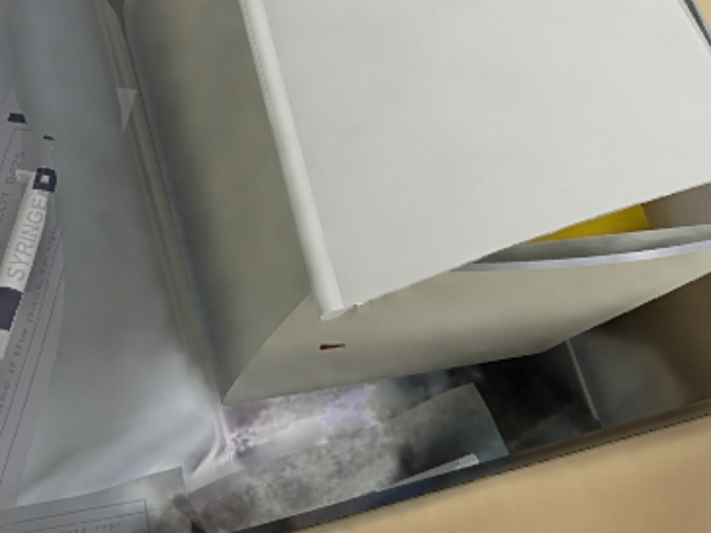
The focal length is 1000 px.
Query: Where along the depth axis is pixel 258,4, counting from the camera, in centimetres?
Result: Around 24.7 cm.
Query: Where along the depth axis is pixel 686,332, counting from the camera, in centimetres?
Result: Around 33.0 cm.
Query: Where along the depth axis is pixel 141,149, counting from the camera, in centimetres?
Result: Around 36.3 cm.
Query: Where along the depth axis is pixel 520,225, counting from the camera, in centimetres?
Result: Around 22.3 cm.
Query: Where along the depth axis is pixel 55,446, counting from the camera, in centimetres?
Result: Around 30.4 cm.
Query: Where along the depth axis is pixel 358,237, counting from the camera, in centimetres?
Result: Around 22.2 cm.
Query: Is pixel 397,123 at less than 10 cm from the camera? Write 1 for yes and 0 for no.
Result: 0
